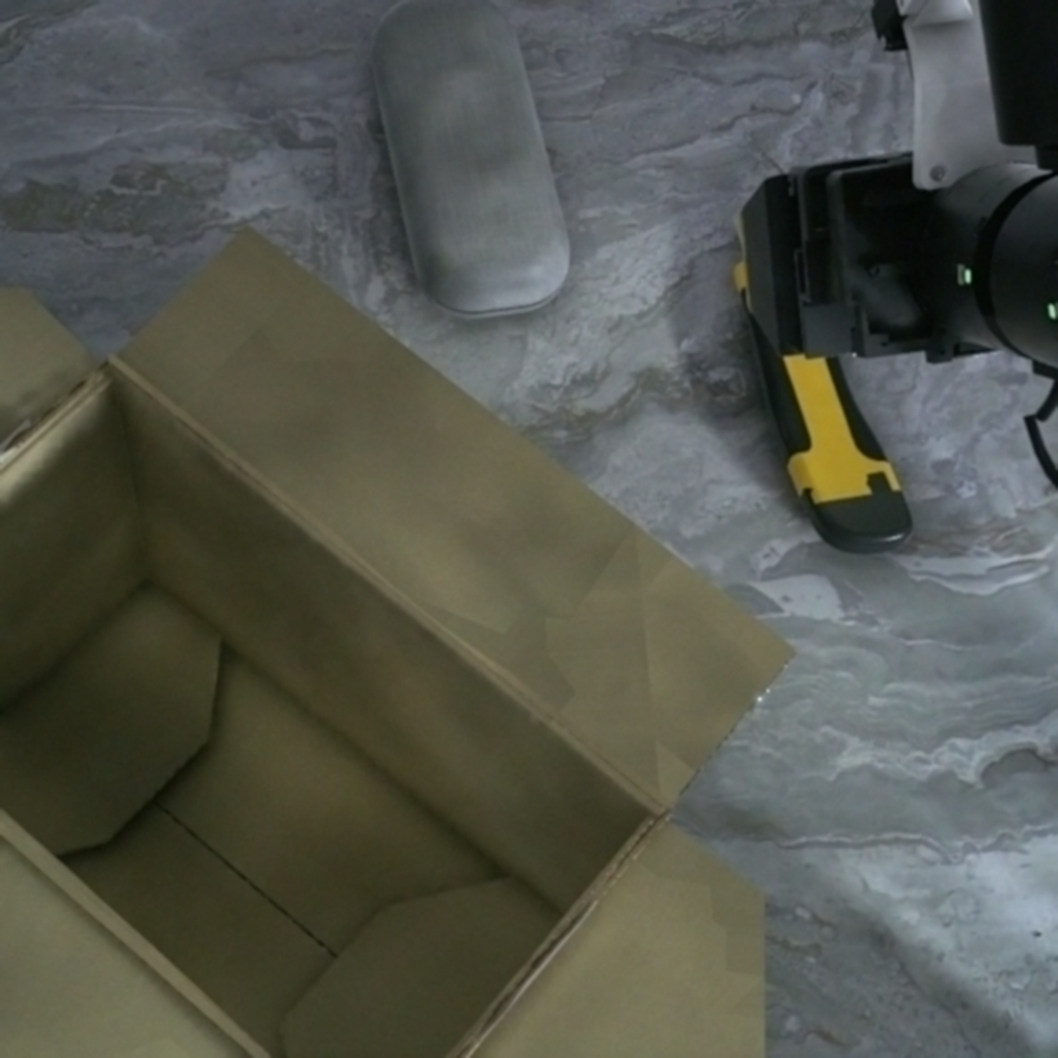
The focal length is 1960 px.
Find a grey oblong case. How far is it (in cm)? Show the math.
Position in the image: (453, 79)
Edges: (392, 171), (542, 139)
Size in pixels = sqrt((542 - 392)^2 + (171 - 139)^2) = 153 px
True size: about 6.5 cm
Distance from the camera = focal length * true size / size in pixels = 1960 * 6.5 / 153 = 83.3 cm
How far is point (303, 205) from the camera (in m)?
0.849
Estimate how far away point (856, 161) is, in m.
0.621
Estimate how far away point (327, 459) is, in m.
0.610
